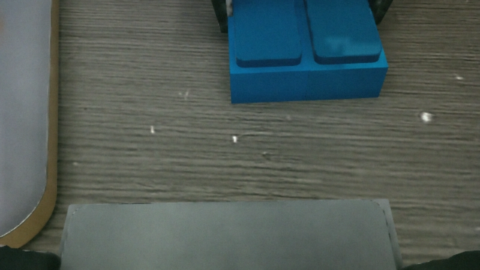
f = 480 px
**In the gripper's own coordinates, how far up or down is the blue toy brick at x=254, y=40 from its approach axis, in cm?**
1.2 centimetres up

**My fingers vs the blue toy brick at x=254, y=40: how far apart, left to right, in cm?**
0.8 centimetres right

**Depth estimate for the blue toy brick at x=254, y=40, please. Give it in cm.**
19.5 centimetres

